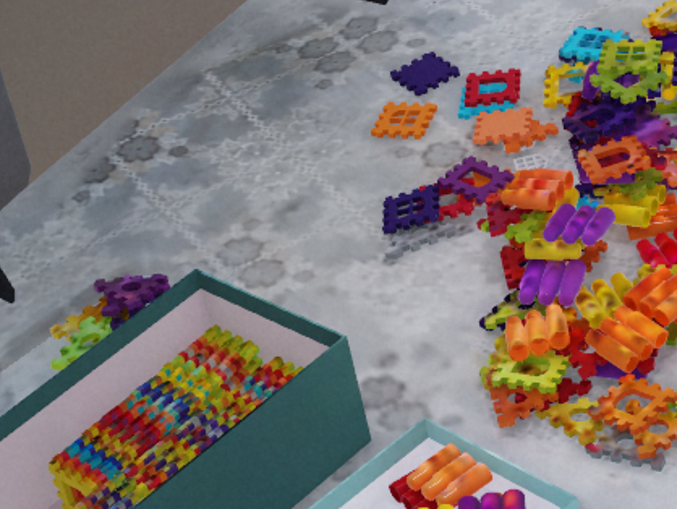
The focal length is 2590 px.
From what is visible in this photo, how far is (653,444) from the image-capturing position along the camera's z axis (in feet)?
5.825

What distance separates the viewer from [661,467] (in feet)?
5.797

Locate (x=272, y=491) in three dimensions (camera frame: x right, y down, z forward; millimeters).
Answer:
(-45, 163, 1790)

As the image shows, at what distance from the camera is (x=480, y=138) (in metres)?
2.108

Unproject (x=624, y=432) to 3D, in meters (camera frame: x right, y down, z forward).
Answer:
(0.198, 0.123, 1.800)

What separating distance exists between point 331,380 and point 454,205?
29.0 centimetres

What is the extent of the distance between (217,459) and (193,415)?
0.393 feet

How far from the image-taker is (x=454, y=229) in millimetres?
2029

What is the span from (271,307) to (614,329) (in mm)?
244

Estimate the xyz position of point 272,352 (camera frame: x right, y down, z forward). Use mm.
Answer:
(-47, 71, 1878)

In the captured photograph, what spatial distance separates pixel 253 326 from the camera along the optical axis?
1877 mm

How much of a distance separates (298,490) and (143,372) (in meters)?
0.158

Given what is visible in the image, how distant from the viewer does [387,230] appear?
2.036 m

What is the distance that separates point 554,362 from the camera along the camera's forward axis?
185.6cm

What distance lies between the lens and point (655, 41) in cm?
210.8

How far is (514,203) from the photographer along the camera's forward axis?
1.952 m

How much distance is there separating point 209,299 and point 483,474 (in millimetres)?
267

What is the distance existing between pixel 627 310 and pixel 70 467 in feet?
1.344

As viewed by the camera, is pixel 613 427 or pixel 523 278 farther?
pixel 523 278
